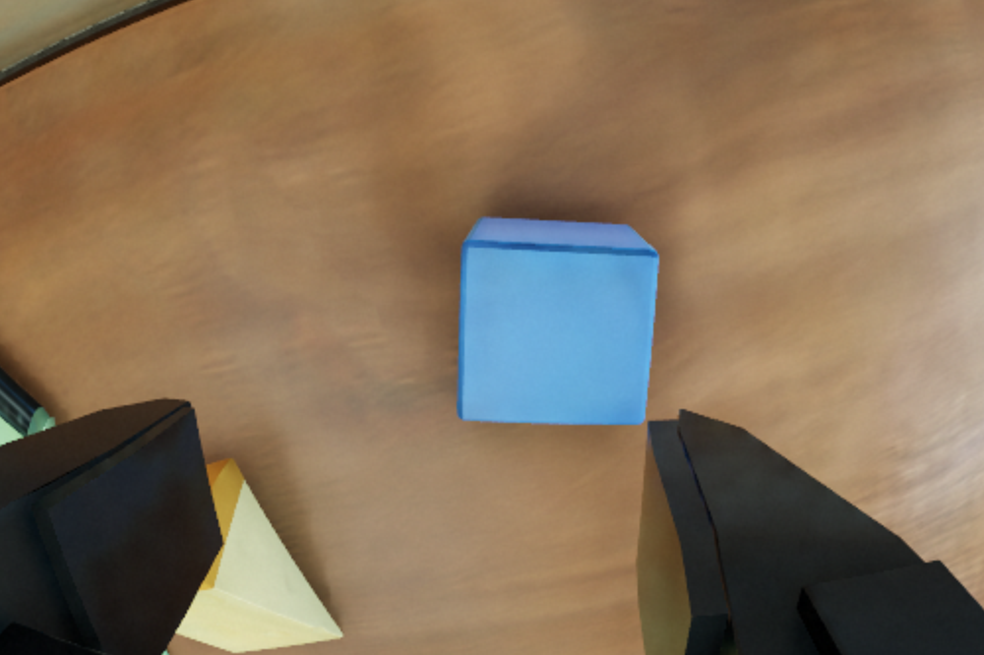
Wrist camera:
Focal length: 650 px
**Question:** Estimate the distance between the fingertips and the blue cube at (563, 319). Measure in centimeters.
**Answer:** About 3.4 cm.

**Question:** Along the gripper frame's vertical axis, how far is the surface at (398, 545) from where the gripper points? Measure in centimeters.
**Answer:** 5.1 cm down.

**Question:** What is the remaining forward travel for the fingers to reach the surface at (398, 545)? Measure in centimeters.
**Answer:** About 5.4 cm.

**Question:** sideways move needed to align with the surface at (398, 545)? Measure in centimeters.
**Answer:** 1.7 cm left.

